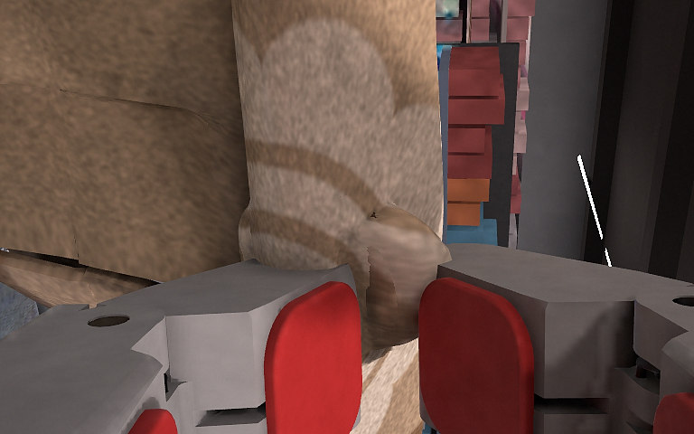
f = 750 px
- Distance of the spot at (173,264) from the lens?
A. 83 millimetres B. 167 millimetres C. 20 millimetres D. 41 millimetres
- B
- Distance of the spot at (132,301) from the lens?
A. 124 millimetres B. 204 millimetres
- A
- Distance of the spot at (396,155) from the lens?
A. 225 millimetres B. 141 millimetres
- B
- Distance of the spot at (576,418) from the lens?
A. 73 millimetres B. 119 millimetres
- B
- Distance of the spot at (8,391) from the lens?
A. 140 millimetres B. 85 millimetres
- B
